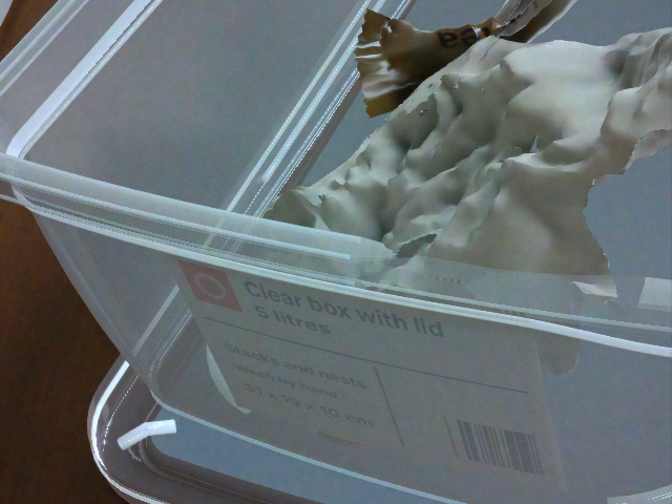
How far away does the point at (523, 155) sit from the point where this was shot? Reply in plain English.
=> About 32.9 centimetres.
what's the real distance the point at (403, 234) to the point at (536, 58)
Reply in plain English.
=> ~5.6 centimetres
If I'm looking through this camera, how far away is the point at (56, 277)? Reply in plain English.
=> 40.4 centimetres.
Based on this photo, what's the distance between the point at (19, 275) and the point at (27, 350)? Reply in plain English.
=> Approximately 3.3 centimetres.
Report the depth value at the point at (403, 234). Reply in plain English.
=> I'd estimate 35.2 centimetres.
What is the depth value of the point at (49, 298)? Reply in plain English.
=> 39.8 centimetres or so.
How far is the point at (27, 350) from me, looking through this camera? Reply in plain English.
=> 38.3 centimetres, roughly.
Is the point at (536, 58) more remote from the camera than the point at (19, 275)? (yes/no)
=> No.
